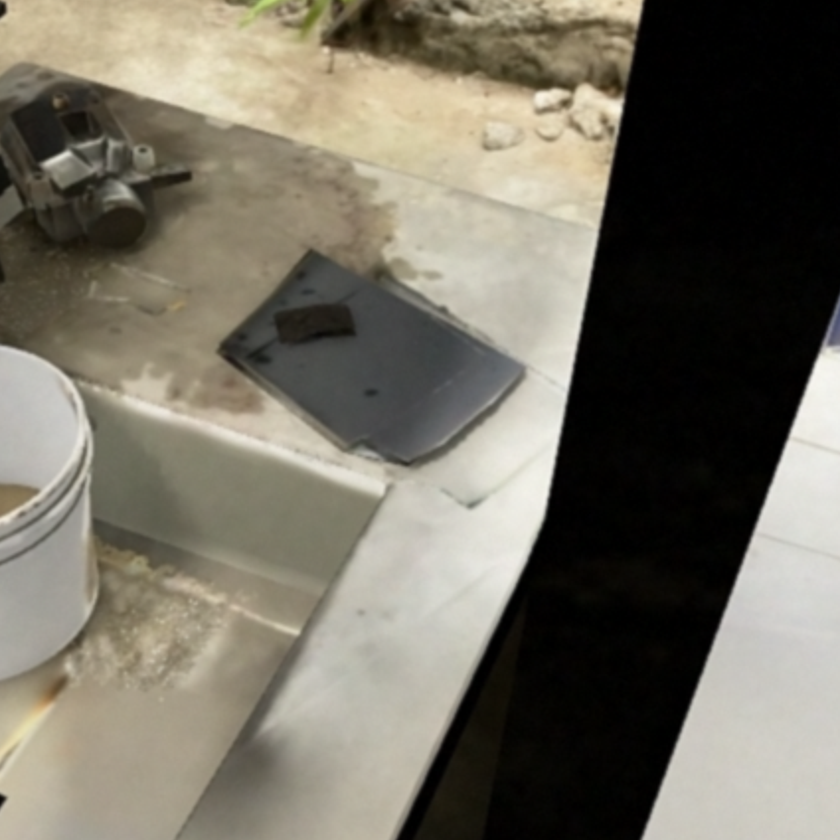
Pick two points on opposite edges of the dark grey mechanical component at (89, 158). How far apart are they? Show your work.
Physical span ~ 10.8 cm
Edge pixels: (37, 223), (120, 122)
Span in pixels = sqrt((120 - 37)**2 + (223 - 122)**2) = 131 px
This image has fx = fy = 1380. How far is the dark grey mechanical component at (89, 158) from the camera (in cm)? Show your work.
Distance = focal length * physical span / span in pixels = 1380 * 10.8 / 131 = 113.8 cm
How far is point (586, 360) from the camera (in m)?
0.815
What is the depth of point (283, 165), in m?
1.246
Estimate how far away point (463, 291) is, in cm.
115.2
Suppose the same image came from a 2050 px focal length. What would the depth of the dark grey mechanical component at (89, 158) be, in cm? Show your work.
Distance = focal length * physical span / span in pixels = 2050 * 10.8 / 131 = 169.0 cm
